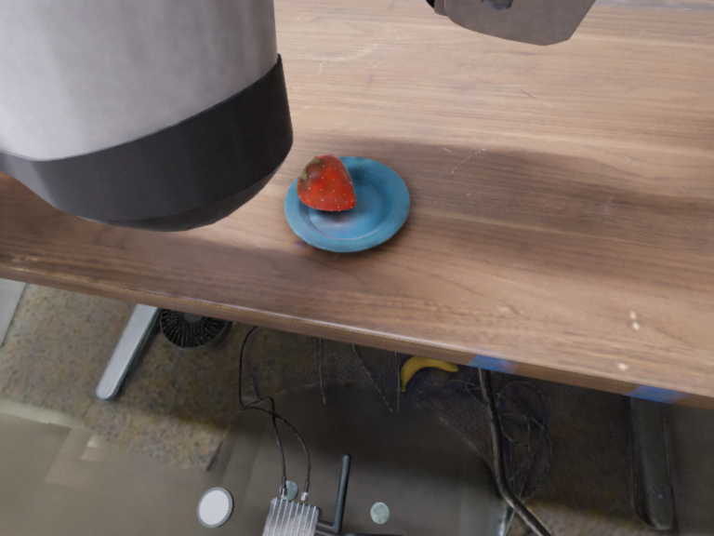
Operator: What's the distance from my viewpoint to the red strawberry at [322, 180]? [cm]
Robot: 30.1 centimeters.
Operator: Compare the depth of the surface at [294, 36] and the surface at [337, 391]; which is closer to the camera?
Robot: The surface at [294, 36].
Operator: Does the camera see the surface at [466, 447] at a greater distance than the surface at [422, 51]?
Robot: Yes.
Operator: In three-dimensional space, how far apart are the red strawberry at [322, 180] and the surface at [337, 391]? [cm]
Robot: 91.7 centimeters.
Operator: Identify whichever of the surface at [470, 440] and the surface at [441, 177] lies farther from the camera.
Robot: The surface at [470, 440].
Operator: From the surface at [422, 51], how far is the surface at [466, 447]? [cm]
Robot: 92.8 centimeters.
